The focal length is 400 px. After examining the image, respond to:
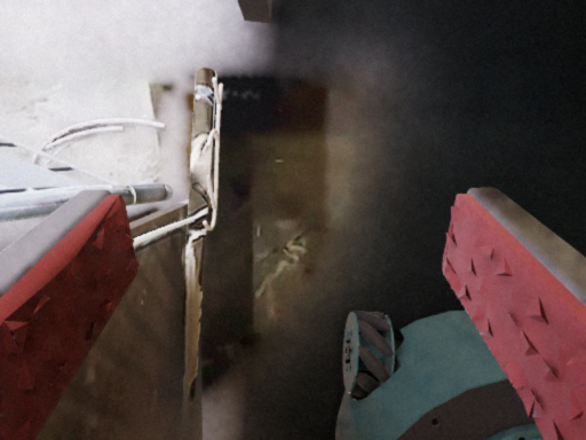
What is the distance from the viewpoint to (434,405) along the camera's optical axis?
19.93 inches

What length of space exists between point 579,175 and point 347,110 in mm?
437

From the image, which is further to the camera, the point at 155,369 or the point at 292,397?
the point at 292,397

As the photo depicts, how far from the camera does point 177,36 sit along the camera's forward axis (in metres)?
0.684

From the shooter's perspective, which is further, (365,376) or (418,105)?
(418,105)

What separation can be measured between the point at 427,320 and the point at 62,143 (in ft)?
2.355

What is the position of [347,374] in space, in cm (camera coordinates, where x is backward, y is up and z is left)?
(-68.8, -26.6, -9.4)

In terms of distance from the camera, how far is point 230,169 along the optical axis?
28.32 inches

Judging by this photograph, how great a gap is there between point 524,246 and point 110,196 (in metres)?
0.066

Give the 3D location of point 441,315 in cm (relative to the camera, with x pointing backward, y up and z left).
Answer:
(-69.8, -16.7, -25.9)

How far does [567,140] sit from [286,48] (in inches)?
20.57

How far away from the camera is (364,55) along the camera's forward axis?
689 mm

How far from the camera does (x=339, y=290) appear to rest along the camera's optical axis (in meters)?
0.755

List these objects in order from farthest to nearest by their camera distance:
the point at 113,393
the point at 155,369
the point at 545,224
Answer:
the point at 545,224 > the point at 155,369 > the point at 113,393

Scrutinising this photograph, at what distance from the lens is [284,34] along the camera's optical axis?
26.91 inches

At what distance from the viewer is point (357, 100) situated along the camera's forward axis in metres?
0.700

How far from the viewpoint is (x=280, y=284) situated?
2.471ft

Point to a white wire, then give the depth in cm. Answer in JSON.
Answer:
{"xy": [150, 123], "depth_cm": 69.9}
